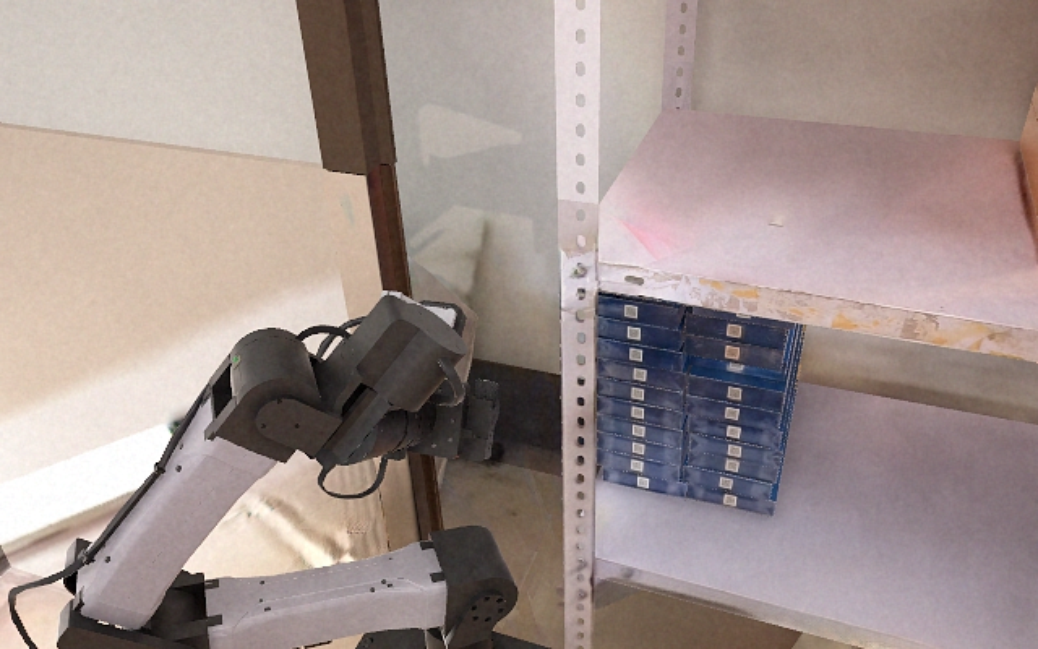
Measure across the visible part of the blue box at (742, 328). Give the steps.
Real size ≈ 10.0 cm
Edge pixels: (685, 319), (784, 336)
Size in the image = sqrt((784 - 685)^2 + (336 - 319)^2) = 100 px
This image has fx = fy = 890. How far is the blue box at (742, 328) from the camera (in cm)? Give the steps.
Depth = focal length * real size / size in the image = 890 * 10.0 / 100 = 89.0 cm
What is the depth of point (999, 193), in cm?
86.8
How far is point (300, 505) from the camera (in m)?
1.05
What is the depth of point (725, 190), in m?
0.89
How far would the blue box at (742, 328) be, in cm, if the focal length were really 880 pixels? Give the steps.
Depth = focal length * real size / size in the image = 880 * 10.0 / 100 = 88.0 cm
